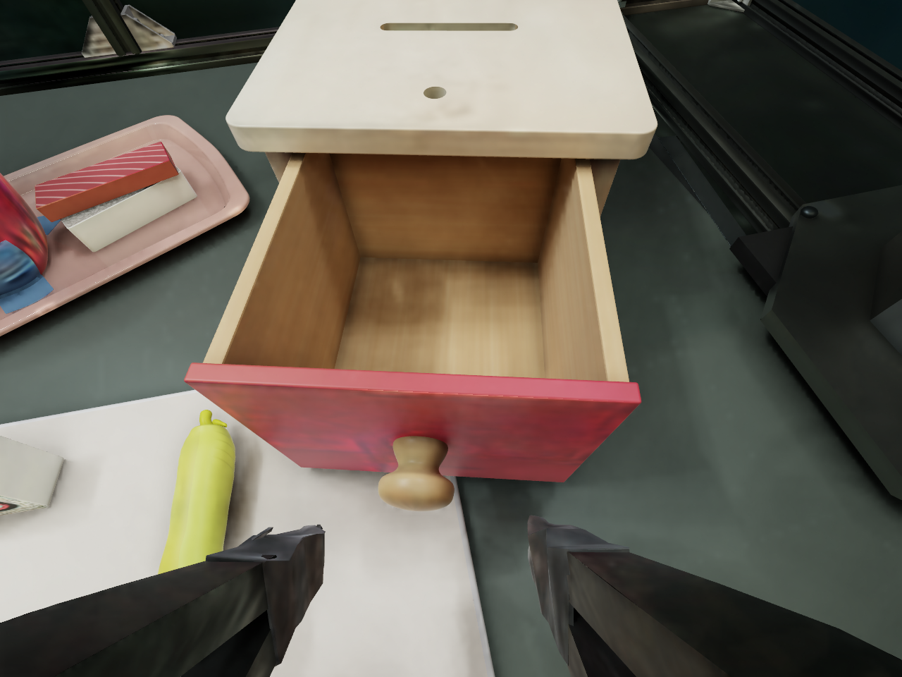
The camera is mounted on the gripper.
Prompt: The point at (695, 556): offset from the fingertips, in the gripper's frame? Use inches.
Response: In the end effector's frame, the offset from the fingertips to the point at (695, 556) is 4.2 inches right, 1.7 inches down and 2.0 inches forward.

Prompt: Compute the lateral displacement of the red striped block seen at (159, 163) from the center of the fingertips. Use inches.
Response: 6.8 inches left to line up with the red striped block seen at (159, 163).

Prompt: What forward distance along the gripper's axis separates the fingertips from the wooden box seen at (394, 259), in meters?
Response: That'd be 0.137 meters.

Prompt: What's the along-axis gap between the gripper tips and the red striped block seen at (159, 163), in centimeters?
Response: The red striped block seen at (159, 163) is 16.6 centimeters ahead.

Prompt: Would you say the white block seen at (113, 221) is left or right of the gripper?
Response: left

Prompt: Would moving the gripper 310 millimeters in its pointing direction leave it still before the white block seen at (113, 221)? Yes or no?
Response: No.

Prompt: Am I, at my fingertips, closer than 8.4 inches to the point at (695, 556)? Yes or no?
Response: Yes.

